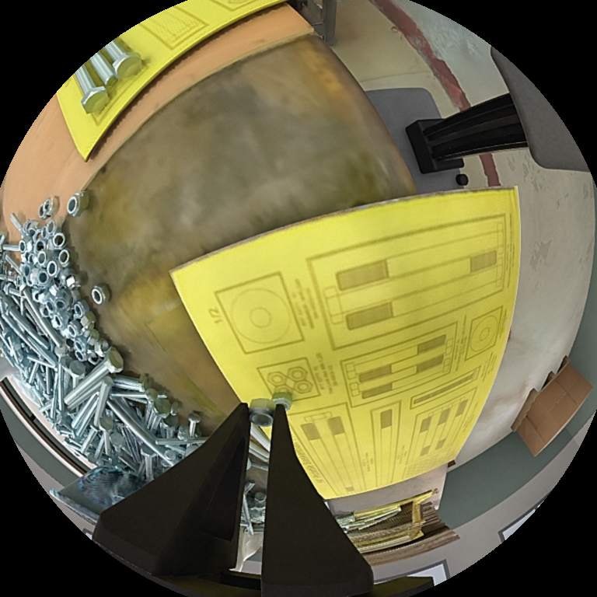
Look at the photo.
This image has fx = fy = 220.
**How much do the fingers need to go left or right to get in line with the yellow template card at <385, 359>? Roughly is fine. Reply in plain English.**
Seen from the wrist camera, the yellow template card at <385, 359> is offset from the fingertips by 0.07 meters right.

**How much reach is still needed along the approach axis to get level with the yellow template card at <385, 359>? Roughly is fine. Reply in plain English.**
Ignoring sideways offset, the yellow template card at <385, 359> is ahead of the fingertips along the tool axis by 0.04 meters.

